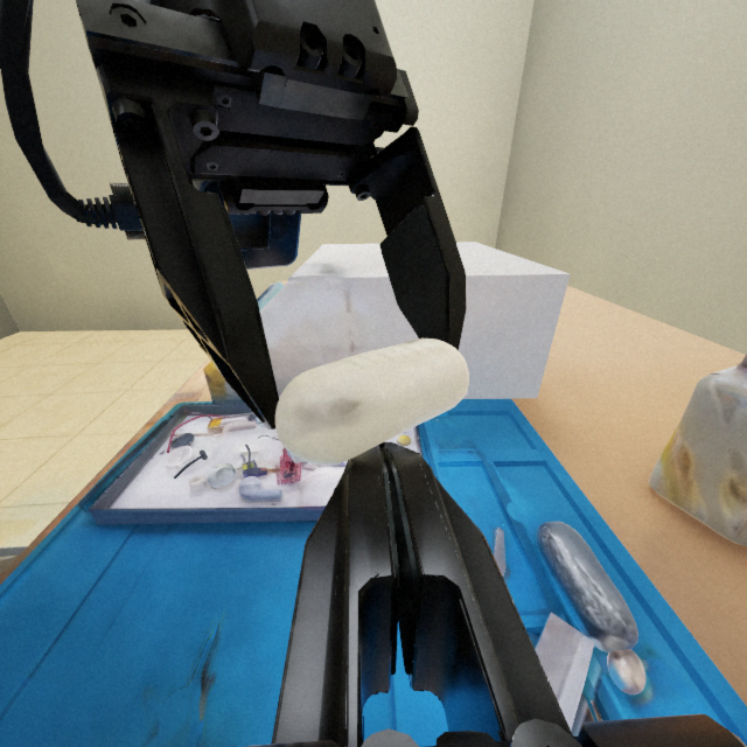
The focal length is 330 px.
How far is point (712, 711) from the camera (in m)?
0.114
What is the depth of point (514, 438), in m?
0.247
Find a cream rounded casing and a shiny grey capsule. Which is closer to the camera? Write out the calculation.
Cream rounded casing: pixel (383, 386), depth ≈ 7.5 cm
Shiny grey capsule: pixel (611, 619), depth ≈ 12.4 cm
Compare the depths: 7.5 < 12.4
Answer: cream rounded casing
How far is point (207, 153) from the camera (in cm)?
9.1
